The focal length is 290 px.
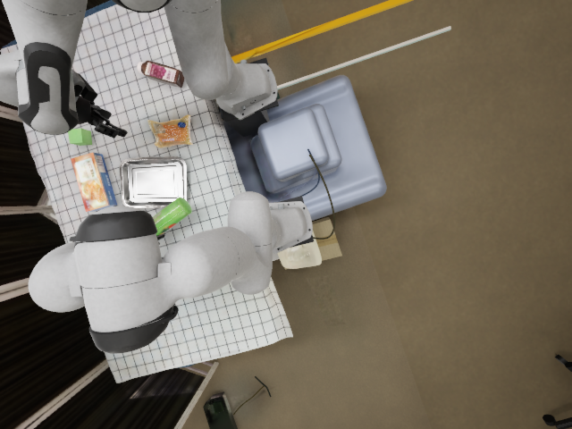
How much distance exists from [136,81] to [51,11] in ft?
2.335

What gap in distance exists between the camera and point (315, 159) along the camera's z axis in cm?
100.8

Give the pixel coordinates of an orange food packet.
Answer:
[180, 128]

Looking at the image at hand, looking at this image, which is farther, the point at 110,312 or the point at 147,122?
the point at 147,122

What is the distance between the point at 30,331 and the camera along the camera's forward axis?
4.131 feet

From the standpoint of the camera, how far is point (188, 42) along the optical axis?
1.995 ft

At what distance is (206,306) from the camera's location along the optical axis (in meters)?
1.108

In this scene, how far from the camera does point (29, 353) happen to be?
123.5 centimetres

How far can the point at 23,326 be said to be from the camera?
1235 mm

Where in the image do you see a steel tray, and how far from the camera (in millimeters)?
[152,188], 1096 millimeters

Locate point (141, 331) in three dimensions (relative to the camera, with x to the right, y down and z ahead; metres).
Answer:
(-0.207, 0.167, 0.419)

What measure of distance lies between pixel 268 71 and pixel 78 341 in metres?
1.567

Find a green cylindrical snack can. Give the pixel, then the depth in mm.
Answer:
(177, 212), 971 mm

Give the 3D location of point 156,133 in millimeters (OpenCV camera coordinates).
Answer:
(-472, -296, 1069)

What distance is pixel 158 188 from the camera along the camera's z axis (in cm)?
109.3

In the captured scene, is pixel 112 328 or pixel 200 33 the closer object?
pixel 112 328

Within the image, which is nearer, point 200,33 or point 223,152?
point 200,33

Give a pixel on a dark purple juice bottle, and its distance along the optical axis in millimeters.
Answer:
(164, 76), 1015 millimeters

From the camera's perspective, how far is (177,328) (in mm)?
1125

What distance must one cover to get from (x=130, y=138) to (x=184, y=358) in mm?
867

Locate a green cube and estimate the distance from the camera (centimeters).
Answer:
[77,136], 106.4 centimeters

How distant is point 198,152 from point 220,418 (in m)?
1.726
